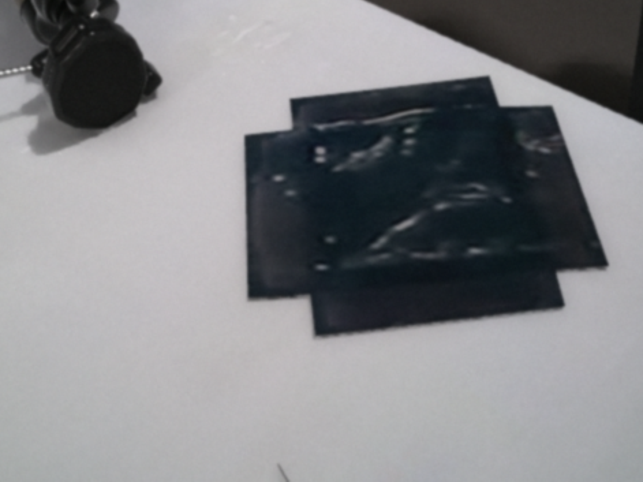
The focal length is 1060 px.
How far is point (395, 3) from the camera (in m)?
1.78
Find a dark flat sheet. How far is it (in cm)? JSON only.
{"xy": [340, 182], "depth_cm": 49.0}
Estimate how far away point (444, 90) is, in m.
0.53
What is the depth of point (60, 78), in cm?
49.6
